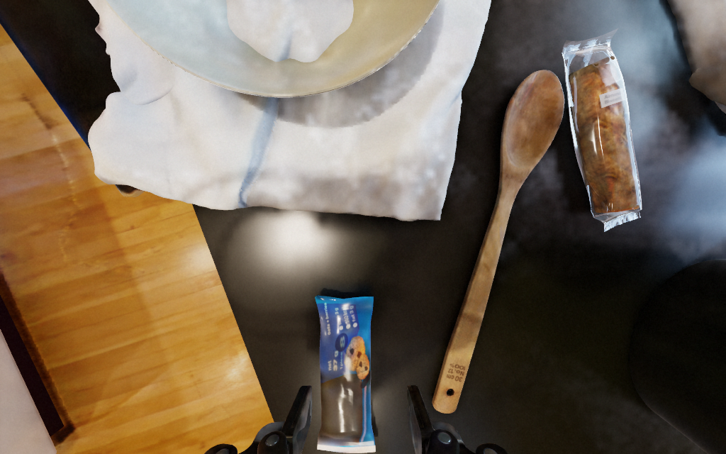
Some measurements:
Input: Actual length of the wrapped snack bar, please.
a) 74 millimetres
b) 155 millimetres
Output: b
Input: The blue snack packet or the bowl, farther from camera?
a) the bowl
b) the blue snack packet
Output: b
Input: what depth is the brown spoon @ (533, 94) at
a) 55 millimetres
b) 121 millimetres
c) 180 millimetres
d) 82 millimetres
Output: c
